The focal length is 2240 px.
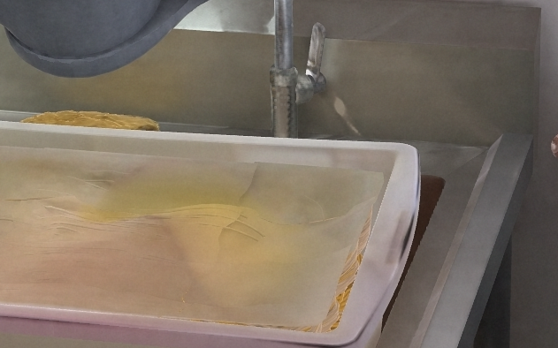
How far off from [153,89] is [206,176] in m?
0.24

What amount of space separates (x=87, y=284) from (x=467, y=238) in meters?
0.36

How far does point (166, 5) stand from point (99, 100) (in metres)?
0.87

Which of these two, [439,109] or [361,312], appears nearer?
[361,312]

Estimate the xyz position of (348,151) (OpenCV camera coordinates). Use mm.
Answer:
(66, -21, 2125)

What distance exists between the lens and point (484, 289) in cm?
200.3

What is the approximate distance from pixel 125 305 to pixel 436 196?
43.1cm

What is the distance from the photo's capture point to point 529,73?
2.22m

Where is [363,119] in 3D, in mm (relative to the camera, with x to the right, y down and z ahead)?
(86, -55, 2291)

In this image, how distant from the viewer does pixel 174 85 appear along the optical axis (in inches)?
91.61

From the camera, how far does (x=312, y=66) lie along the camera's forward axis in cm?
225.4

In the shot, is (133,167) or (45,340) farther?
(133,167)

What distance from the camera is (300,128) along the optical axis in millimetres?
2314

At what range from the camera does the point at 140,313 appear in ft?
6.15

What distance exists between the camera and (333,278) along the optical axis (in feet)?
6.30

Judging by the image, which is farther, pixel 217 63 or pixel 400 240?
pixel 217 63

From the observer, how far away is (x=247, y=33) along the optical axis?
227.9 cm

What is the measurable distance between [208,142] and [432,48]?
0.26m

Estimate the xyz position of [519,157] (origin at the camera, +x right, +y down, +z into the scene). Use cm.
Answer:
(23.5, -1.6, 220.4)

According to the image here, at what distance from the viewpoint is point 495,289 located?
2.31 metres

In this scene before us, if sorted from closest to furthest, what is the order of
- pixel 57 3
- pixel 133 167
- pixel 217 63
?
pixel 57 3, pixel 133 167, pixel 217 63

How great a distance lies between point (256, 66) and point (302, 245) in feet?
1.07

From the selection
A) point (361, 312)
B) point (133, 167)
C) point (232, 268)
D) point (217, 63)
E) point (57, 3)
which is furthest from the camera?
point (217, 63)
